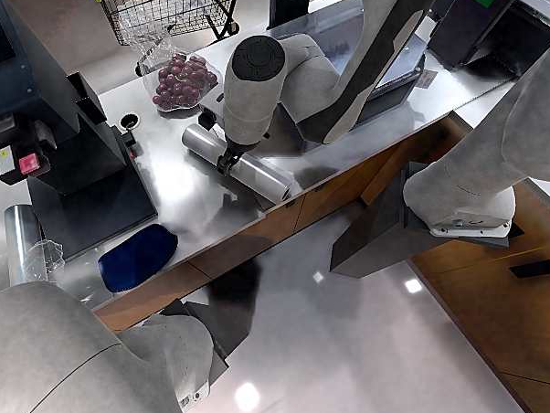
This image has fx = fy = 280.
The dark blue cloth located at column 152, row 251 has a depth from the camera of 0.62 m.
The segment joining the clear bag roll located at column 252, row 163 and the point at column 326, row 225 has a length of 0.94 m.
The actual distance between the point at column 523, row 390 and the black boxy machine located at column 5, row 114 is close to 1.74 m.
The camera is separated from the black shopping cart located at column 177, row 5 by 1.40 m.
